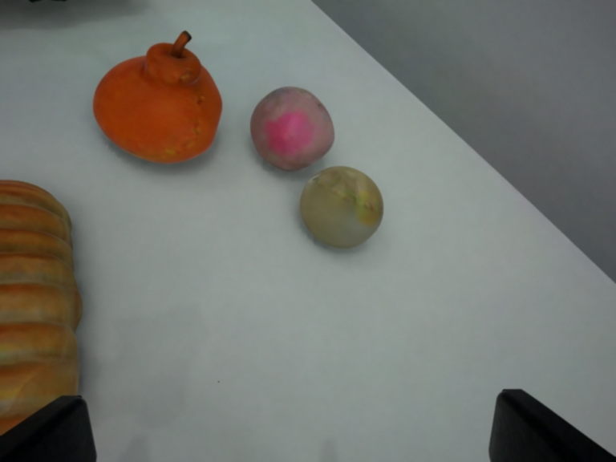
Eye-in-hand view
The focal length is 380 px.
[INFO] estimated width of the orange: 8.7 centimetres.
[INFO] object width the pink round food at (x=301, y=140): 6.9 centimetres.
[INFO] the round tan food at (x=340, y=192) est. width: 6.7 centimetres.
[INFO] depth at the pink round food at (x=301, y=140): 30.2 centimetres.
